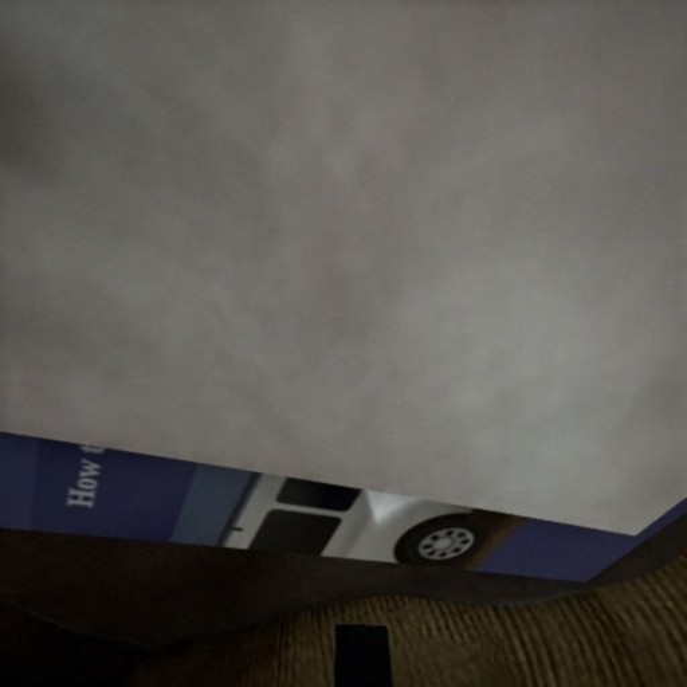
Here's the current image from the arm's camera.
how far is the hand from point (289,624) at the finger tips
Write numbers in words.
six inches
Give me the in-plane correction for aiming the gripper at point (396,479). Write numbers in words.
right: zero inches and up: two inches
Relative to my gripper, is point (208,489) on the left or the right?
left
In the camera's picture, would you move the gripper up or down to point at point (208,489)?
up
